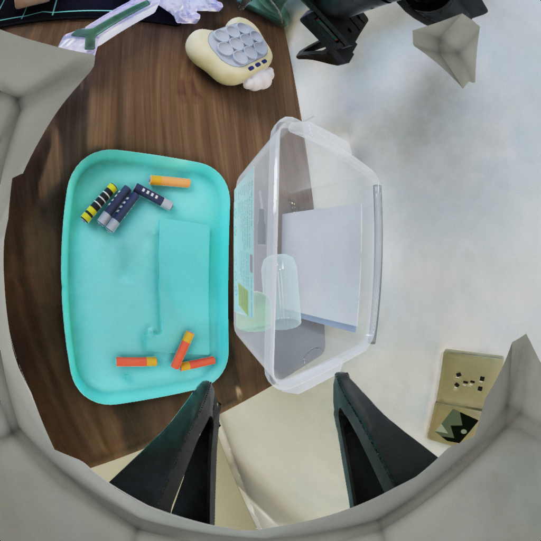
<question>Which object has the greater depth, the clear plastic storage box located at (316, 351) or the black yellow battery located at (92, 212)?
A) the clear plastic storage box
B) the black yellow battery</question>
<answer>A</answer>
<question>In this image, which is closer: the white card located at (329, 272) or the orange battery located at (158, 181)?
A) the orange battery
B) the white card</question>
<answer>A</answer>
<question>What's the camera depth reading for the silver blue battery located at (146, 195)?
A) 0.419 m
B) 0.225 m</question>
<answer>B</answer>
<question>The surface at (211, 519) — depth?
A) 0.292 m
B) 0.137 m
C) 0.625 m
D) 0.064 m</question>
<answer>D</answer>
<question>how far the orange battery located at (158, 181) from the white card located at (329, 272)
A) 0.217 m
B) 0.371 m
C) 0.126 m</question>
<answer>A</answer>
<question>If I'm looking through this camera, how far away is the surface at (234, 188)?
A) 0.302 m
B) 0.505 m</question>
<answer>A</answer>
<question>If I'm looking through this camera, how far away is the surface at (128, 447)?
A) 0.102 m
B) 0.224 m</question>
<answer>B</answer>
<question>Judging by depth only, is the surface at (359, 101) nearer to the viewer than the surface at (142, 238)?
A) No
B) Yes</question>
<answer>A</answer>
